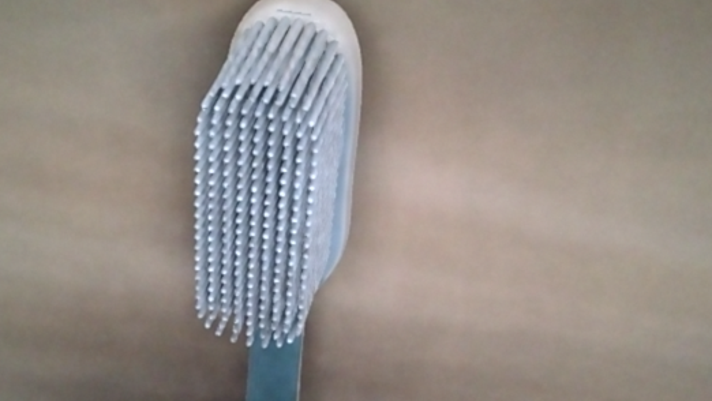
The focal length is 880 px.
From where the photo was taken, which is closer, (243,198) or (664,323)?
(243,198)

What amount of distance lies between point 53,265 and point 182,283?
1.4cm

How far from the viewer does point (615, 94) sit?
8.5 centimetres

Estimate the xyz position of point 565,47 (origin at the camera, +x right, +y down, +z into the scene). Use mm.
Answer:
(19, -14, 81)

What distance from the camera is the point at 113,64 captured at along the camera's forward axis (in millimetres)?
78

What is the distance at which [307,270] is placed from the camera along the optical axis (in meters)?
0.07

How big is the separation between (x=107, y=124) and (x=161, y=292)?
21 millimetres

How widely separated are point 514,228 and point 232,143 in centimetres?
3.7

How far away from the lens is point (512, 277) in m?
0.10

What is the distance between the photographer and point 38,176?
0.276 feet

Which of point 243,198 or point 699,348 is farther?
point 699,348

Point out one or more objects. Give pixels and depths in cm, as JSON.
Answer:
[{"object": "blue toothbrush", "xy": [285, 141], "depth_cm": 6.6}]

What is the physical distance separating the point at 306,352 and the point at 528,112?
1.46 inches

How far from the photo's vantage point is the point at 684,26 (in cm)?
8.1

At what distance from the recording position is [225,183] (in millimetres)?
68

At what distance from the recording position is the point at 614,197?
9.1cm

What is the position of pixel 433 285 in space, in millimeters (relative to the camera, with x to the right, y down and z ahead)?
(8, 9, 96)
